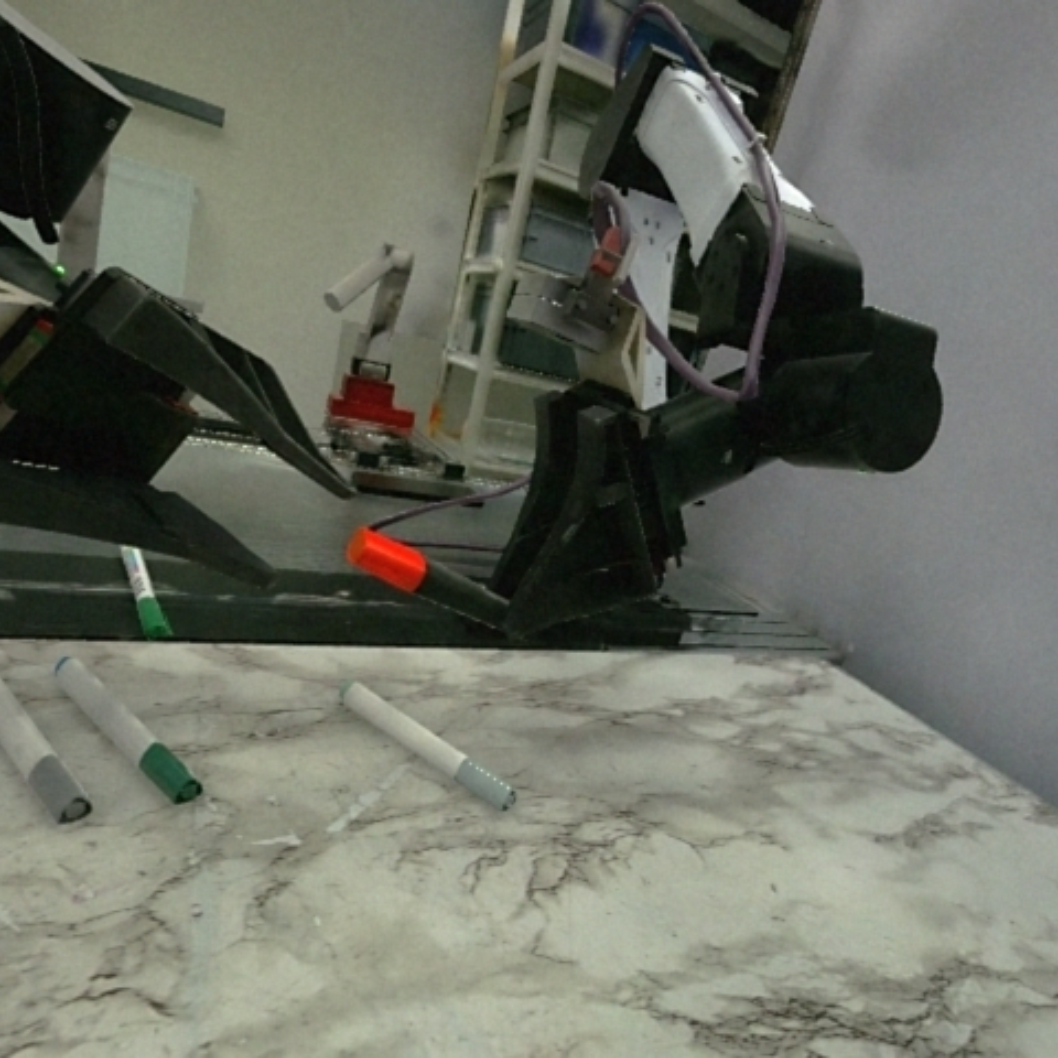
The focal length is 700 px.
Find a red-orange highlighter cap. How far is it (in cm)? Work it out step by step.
Pixel: (369, 556)
Endpoints: (350, 541), (422, 577)
Apparent size = √((422 - 350)² + (577 - 541)²) = 80 px
Real size ≈ 3.8 cm
Distance = focal length · real size / apparent size = 700 · 3.8 / 80 = 33.2 cm
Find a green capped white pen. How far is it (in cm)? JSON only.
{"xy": [128, 726], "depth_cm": 31.4}
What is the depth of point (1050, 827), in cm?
45.1
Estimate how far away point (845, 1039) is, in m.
0.258
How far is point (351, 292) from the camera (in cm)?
85.9
